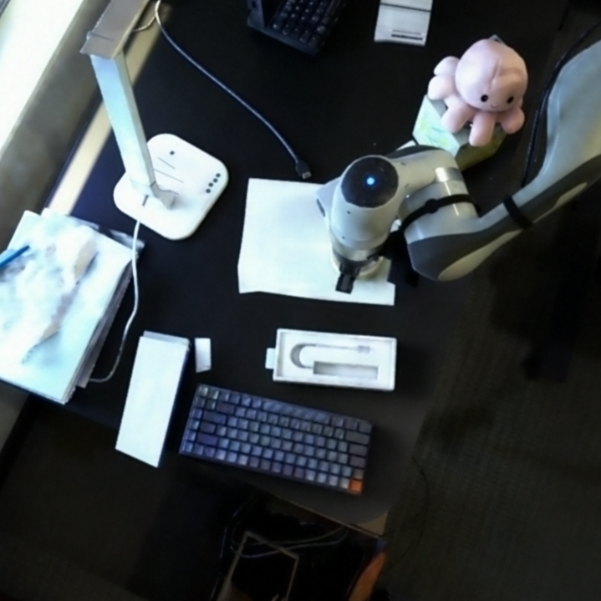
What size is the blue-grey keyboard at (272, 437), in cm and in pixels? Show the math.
Actual size ≈ 30.7 cm
Endpoints: (189, 419), (368, 459)
Apparent size = √((368 − 189)² + (459 − 419)²) = 183 px
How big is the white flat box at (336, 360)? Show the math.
Actual size ≈ 22.4 cm
Endpoints: (266, 354), (395, 365)
Apparent size = √((395 − 266)² + (365 − 354)²) = 129 px
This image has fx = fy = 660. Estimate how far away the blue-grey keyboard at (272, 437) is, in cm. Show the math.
Depth = focal length × actual size ÷ apparent size = 660 × 30.7 ÷ 183 = 110.7 cm
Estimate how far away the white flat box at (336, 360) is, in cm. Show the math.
Depth = focal length × actual size ÷ apparent size = 660 × 22.4 ÷ 129 = 114.6 cm
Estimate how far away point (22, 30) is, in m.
1.298
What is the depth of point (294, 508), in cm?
179.4
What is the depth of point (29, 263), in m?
1.174
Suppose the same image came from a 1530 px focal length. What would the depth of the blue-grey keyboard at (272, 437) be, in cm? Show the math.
Depth = focal length × actual size ÷ apparent size = 1530 × 30.7 ÷ 183 = 256.7 cm
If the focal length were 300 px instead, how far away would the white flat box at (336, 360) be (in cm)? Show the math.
Depth = focal length × actual size ÷ apparent size = 300 × 22.4 ÷ 129 = 52.1 cm
